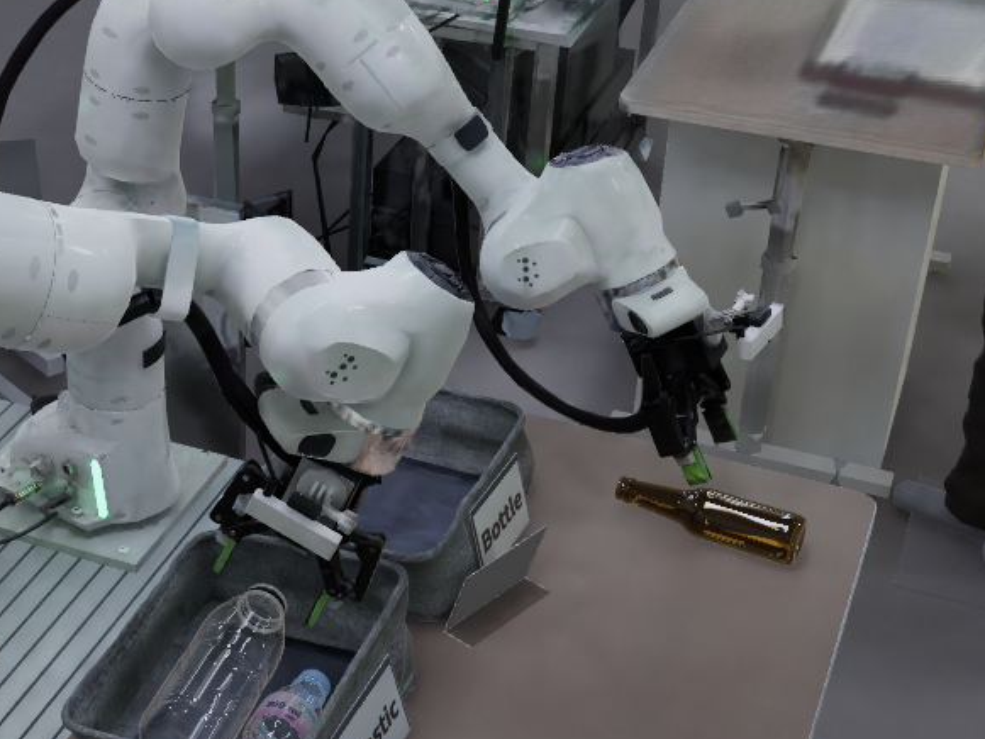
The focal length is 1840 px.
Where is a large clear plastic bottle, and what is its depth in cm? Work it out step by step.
Position in the image: (219, 682)
Edge pixels: (184, 651), (259, 694)
Apparent size = √((259 − 184)² + (694 − 651)²) = 86 px
True size ≈ 7.5 cm
Depth = focal length × true size ÷ apparent size = 1840 × 7.5 ÷ 86 = 160.5 cm
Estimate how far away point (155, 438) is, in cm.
209.5
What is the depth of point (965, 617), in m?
3.141
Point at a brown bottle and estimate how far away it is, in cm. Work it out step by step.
Position in the image: (673, 504)
Edge pixels: (617, 485), (803, 543)
Apparent size = √((803 − 617)² + (543 − 485)²) = 195 px
True size ≈ 19.3 cm
Depth = focal length × true size ÷ apparent size = 1840 × 19.3 ÷ 195 = 182.1 cm
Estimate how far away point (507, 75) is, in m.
3.674
